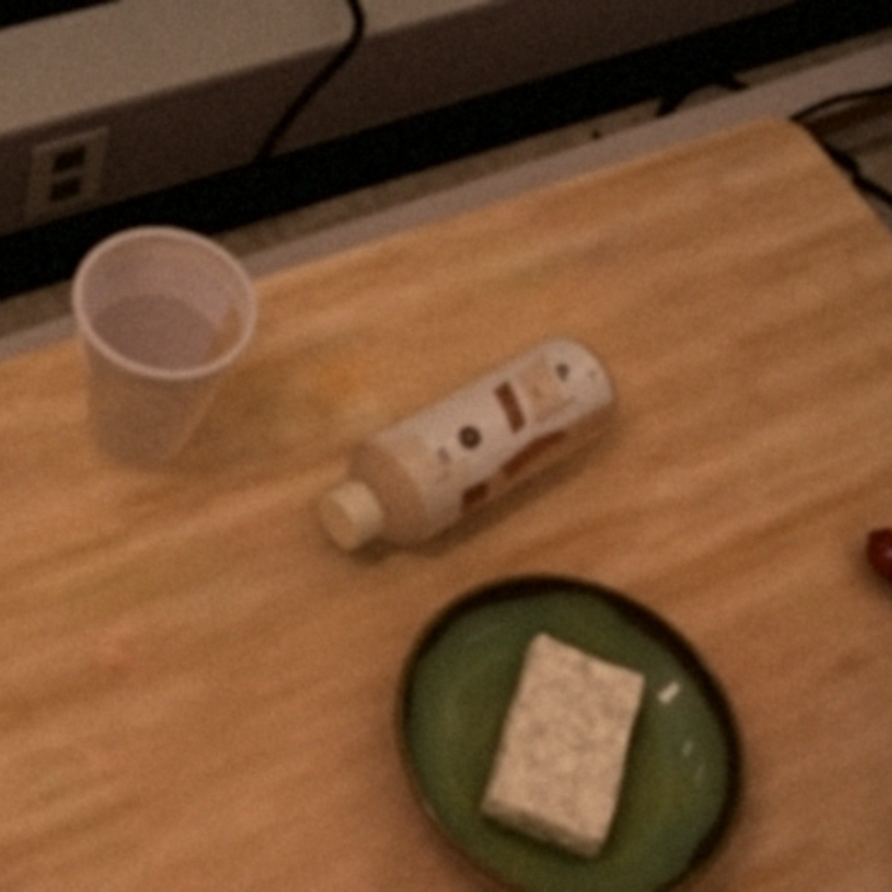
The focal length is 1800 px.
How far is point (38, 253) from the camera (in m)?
1.663
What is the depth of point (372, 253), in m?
1.217
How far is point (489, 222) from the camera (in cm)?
125.0
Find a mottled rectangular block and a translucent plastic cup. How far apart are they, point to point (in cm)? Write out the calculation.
Mottled rectangular block: at (552, 800), depth ~ 97.0 cm
Translucent plastic cup: at (157, 287), depth ~ 106.5 cm
Difference in the image plane ~ 35.8 cm
Depth difference = 106.5 - 97.0 = 9.5 cm
Straight-line distance = sqrt(difference in the image plane**2 + depth difference**2) = sqrt(35.8**2 + 9.5**2) = 37.0 cm
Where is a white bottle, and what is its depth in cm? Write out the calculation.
Position in the image: (420, 458)
Edges: (459, 390), (512, 486)
Apparent size = sqrt((512 - 459)**2 + (486 - 390)**2) = 110 px
Actual size ~ 6.7 cm
Depth = focal length * actual size / apparent size = 1800 * 6.7 / 110 = 109.6 cm
